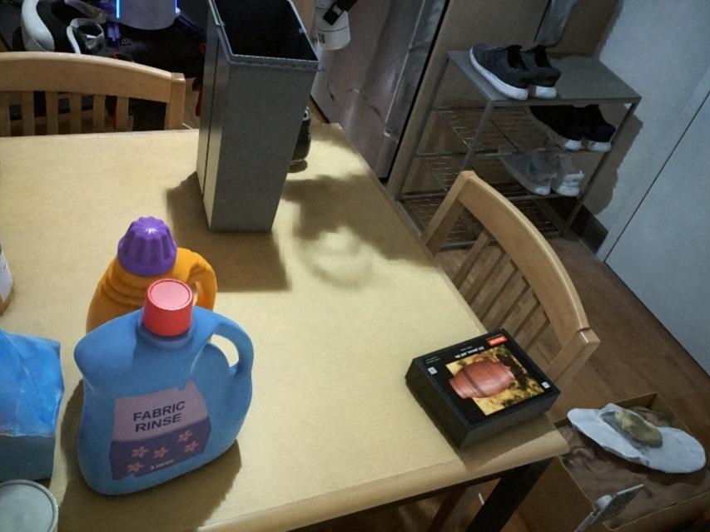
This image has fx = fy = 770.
**Is the gap between the camera and the wooden chair located at (2, 71) smaller than 6.3ft? Write 1 for yes and 0 for no.**
1

**How far away from the viewer does the blue detergent bottle located at (148, 403) sit in feet?**
Close to 2.8ft.

**From where this photo was taken, how far away is the gray bin located at (236, 133) in feet?**
4.1ft or so.

**What distance separates the shoe rack located at (601, 82) from the camera in feet?**
Somewhere near 8.7ft.

**So how far is the black box located at (492, 402) from point (642, 327) in feet?**
The distance is about 5.8ft.

**Work out how far point (642, 327) is from the camera's viewpoint. Report lengths in feet.**
9.0ft, roughly.

**Depth estimate for the black box located at (492, 402), please. Report lengths in feet.**
Depth: 3.8ft.

